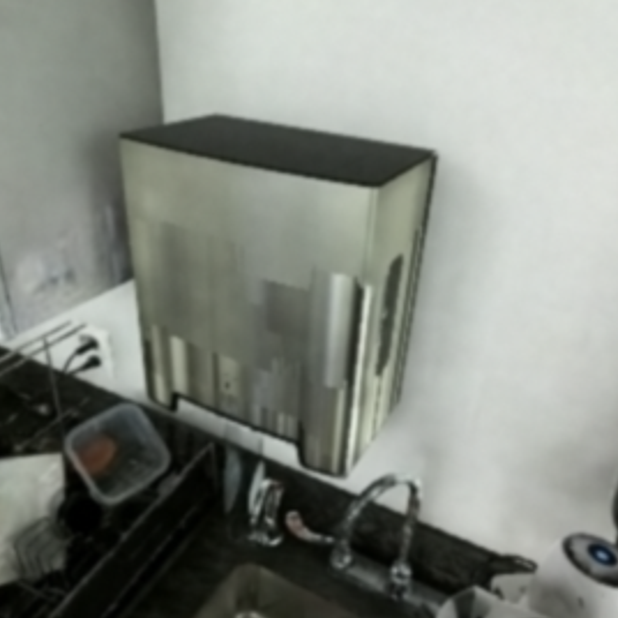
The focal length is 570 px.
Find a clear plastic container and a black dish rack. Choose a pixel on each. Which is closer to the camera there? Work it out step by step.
Clear plastic container: pixel (107, 466), depth ≈ 102.3 cm
Black dish rack: pixel (98, 577), depth ≈ 78.7 cm
Depths: 78.7 < 102.3
Closer: black dish rack
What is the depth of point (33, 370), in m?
1.29
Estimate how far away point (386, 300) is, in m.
0.67
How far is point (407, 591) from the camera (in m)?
0.94
